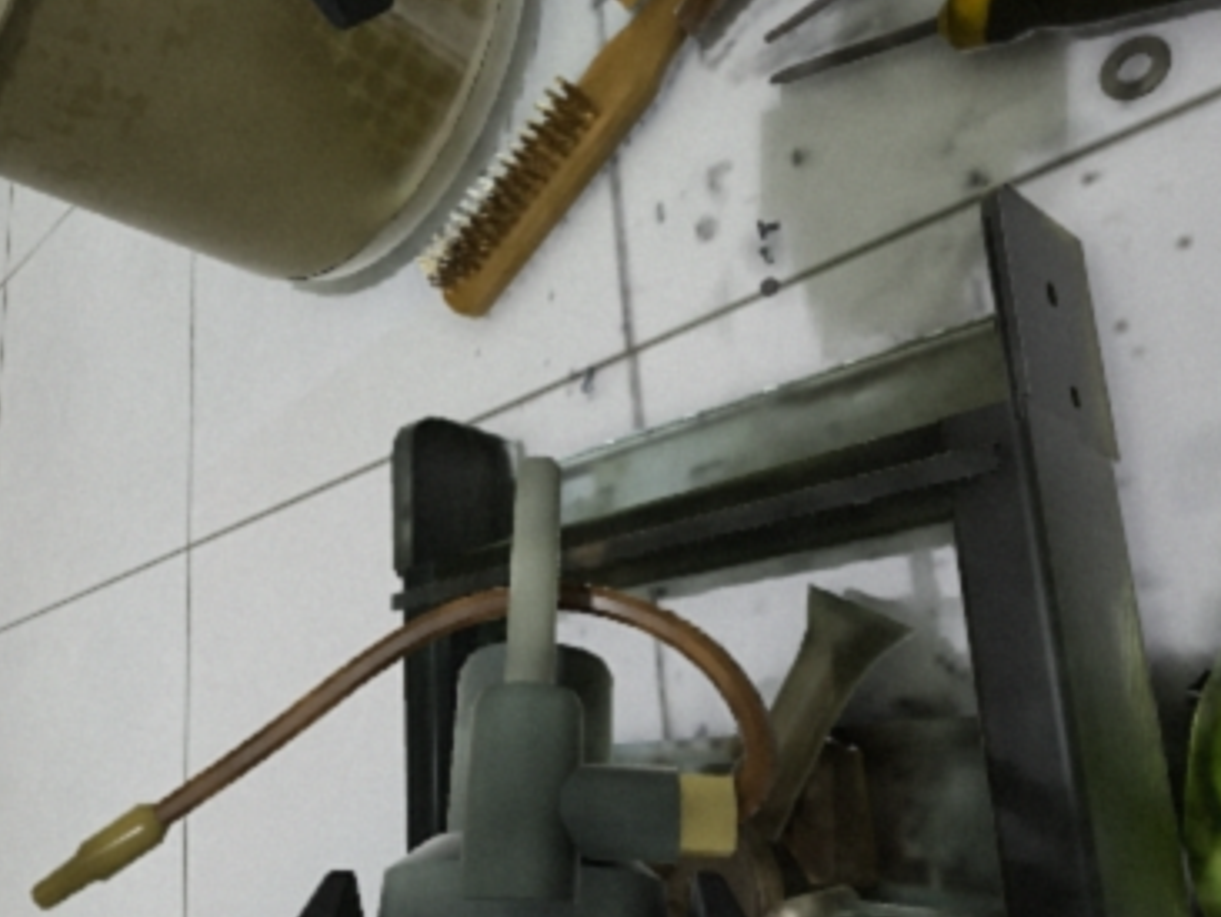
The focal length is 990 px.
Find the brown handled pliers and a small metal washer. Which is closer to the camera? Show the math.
Brown handled pliers: at (695, 18), depth ≈ 42.2 cm
Small metal washer: at (1109, 71), depth ≈ 32.3 cm
Comparison: 32.3 < 42.2
Answer: small metal washer
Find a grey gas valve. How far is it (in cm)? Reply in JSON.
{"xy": [552, 818], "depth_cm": 10.4}
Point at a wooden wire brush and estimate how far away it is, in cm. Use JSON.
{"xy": [572, 135], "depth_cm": 47.3}
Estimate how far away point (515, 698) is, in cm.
10.9
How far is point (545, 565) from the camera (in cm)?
11.9
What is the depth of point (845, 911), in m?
0.322
